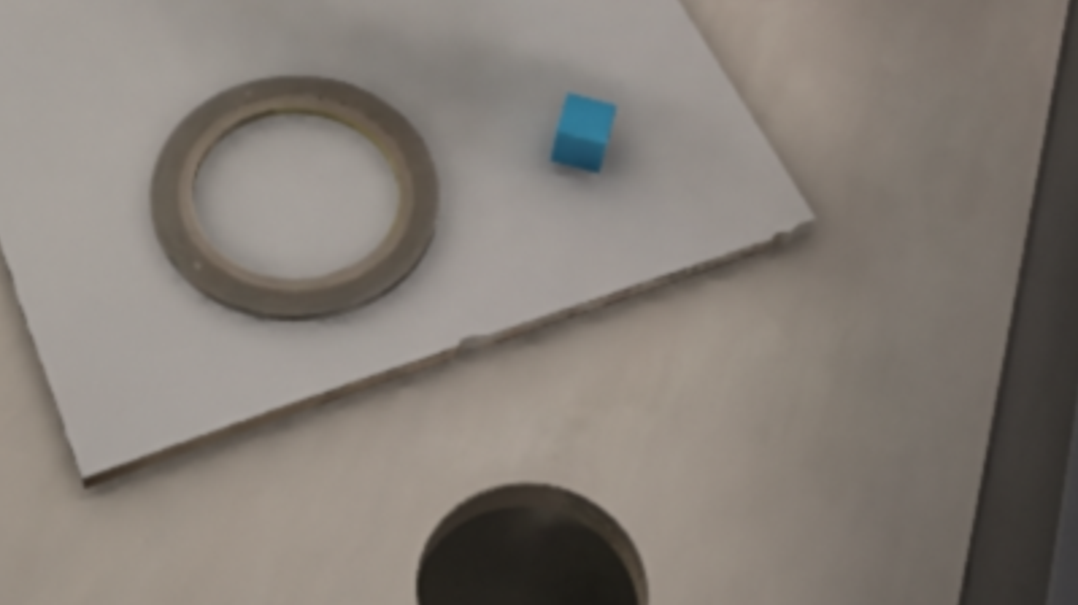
Tell me how wide the blue cube is. 2.0 cm.
What depth would a depth sensor at the camera report for the blue cube? 71.1 cm.
